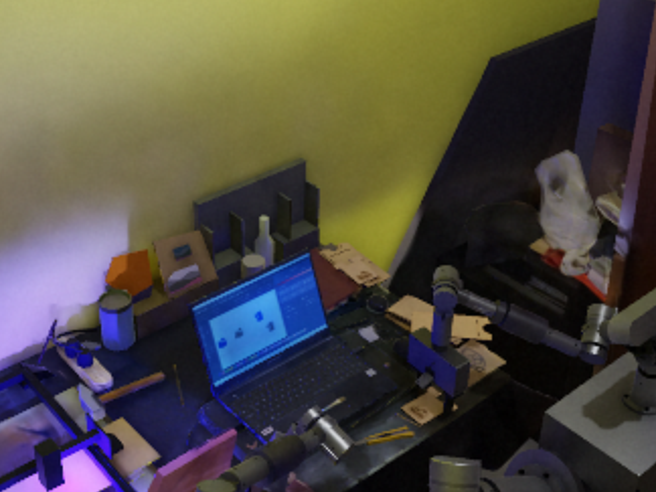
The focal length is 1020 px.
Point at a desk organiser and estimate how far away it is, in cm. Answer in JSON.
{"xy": [296, 223], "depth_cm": 287.1}
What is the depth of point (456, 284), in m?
2.199
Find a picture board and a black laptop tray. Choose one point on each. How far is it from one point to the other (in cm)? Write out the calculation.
Picture board: at (183, 276), depth ≈ 258.1 cm
Black laptop tray: at (403, 377), depth ≈ 240.4 cm
Gap in the image plane ≈ 58.2 cm
Depth gap = 258.1 − 240.4 = 17.7 cm
Total distance = √(gap in the image plane² + depth gap²) = √(58.2² + 17.7²) = 60.8 cm
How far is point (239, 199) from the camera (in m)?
2.693
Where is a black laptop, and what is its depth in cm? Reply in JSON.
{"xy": [246, 324], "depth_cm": 237.5}
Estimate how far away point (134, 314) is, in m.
2.512
